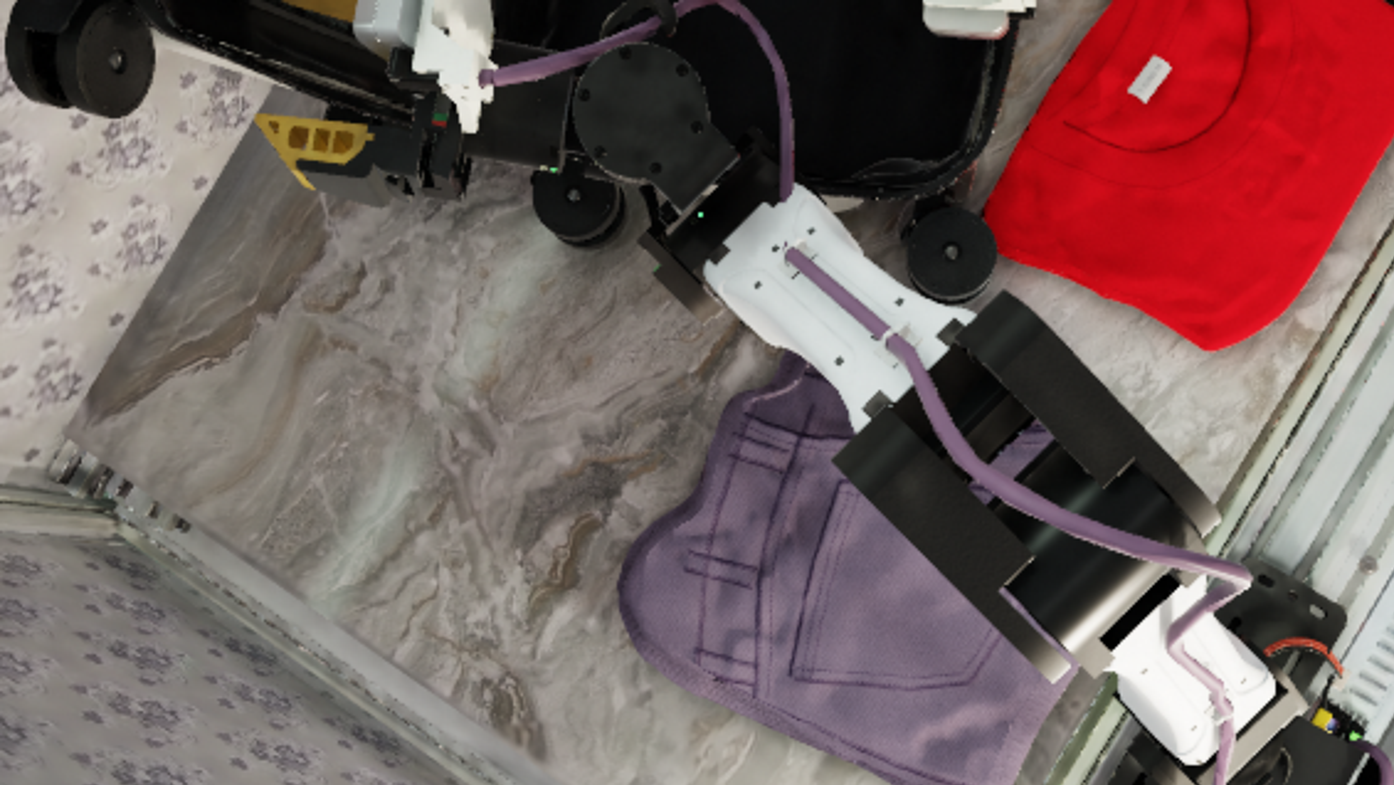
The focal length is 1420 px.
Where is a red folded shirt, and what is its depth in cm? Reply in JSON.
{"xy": [1217, 129], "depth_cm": 90.3}
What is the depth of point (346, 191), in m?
0.681
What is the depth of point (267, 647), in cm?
105.6
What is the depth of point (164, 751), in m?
0.791
